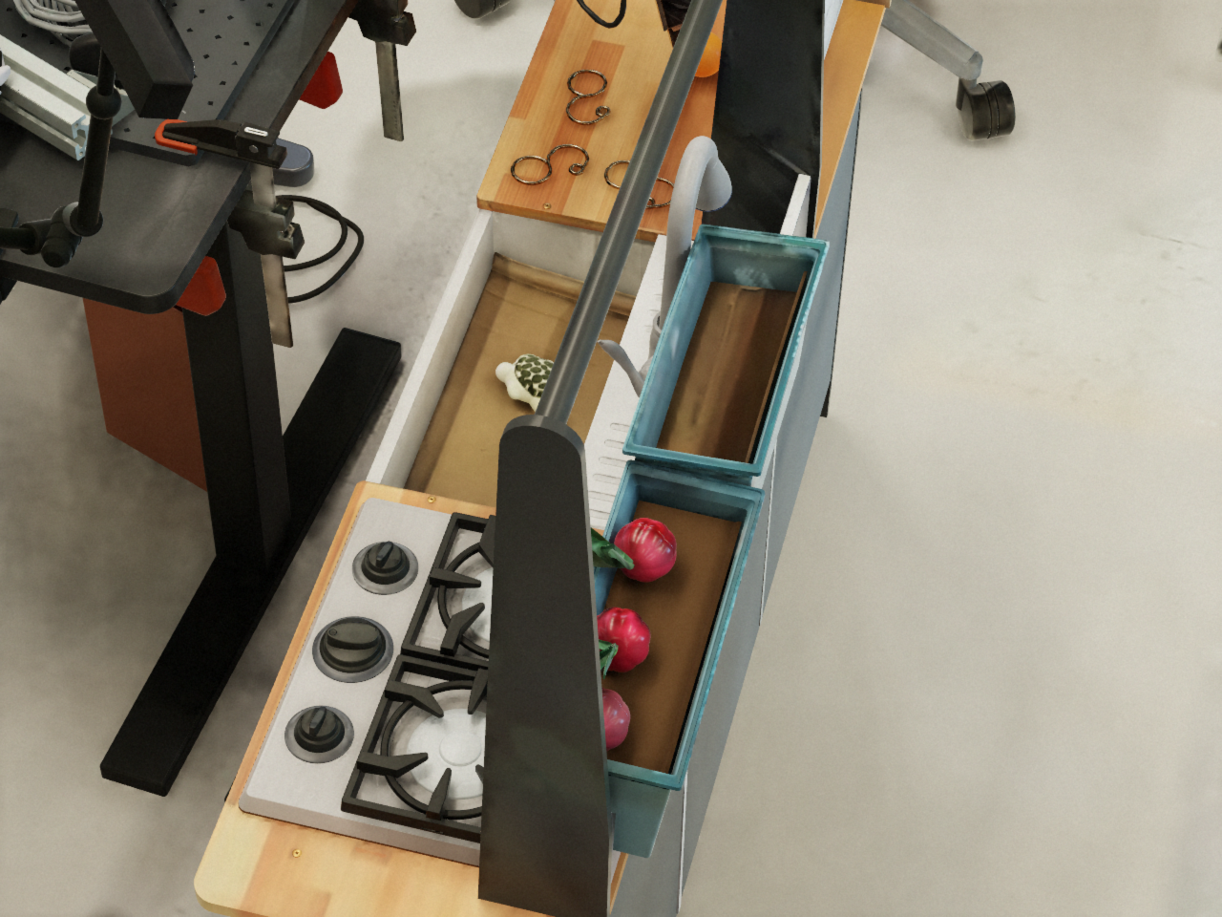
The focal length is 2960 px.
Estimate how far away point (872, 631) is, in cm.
297.3
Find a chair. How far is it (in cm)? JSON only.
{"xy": [982, 117], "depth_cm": 339.1}
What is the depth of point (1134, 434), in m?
3.148
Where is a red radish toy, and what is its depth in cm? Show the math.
Location: (633, 543)
Edges: (632, 521), (636, 579)
Size in the image = √((636 − 632)² + (579 − 521)²) = 58 px
Actual size ≈ 4.1 cm
Distance = focal length × actual size / size in the image = 2960 × 4.1 / 58 = 209.2 cm
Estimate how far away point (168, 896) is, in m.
2.762
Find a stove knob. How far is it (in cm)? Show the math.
Location: (361, 652)
Edges: (320, 645), (385, 645)
Size in the image = 385 − 320 = 65 px
Actual size ≈ 4.9 cm
Distance = focal length × actual size / size in the image = 2960 × 4.9 / 65 = 223.1 cm
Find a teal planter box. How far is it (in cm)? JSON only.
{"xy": [741, 276], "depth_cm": 231.2}
